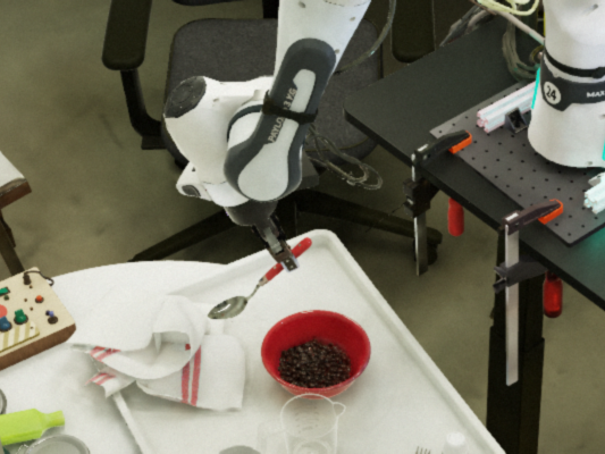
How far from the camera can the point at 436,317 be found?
11.762ft

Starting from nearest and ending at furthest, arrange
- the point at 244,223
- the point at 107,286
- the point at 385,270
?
the point at 244,223 → the point at 107,286 → the point at 385,270

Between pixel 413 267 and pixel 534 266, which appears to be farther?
pixel 413 267

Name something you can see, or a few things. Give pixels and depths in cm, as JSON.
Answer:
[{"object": "red handled spoon", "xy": [229, 308], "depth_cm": 245.1}, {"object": "clear measuring jug", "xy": [301, 427], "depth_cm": 240.8}, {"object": "white towel", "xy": [159, 325], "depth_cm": 248.5}, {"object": "red bowl", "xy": [280, 341], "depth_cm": 252.0}]

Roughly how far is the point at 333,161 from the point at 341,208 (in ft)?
1.051

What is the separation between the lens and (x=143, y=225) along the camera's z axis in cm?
384.3

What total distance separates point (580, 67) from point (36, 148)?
6.745 feet

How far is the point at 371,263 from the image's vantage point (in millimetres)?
3713

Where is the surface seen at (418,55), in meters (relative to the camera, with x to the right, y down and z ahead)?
(0.227, -0.338, 3.278)

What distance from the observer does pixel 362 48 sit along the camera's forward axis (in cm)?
351.4

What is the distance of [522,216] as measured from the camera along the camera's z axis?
2.302m

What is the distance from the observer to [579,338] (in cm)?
351.8

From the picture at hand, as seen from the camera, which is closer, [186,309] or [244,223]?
[244,223]

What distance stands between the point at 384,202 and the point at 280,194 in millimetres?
1730

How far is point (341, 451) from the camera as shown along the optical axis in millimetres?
2401

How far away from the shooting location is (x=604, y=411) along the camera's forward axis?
132.74 inches

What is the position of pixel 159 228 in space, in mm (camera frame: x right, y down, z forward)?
(-328, 4, 3832)

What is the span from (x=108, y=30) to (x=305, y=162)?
1.202 metres
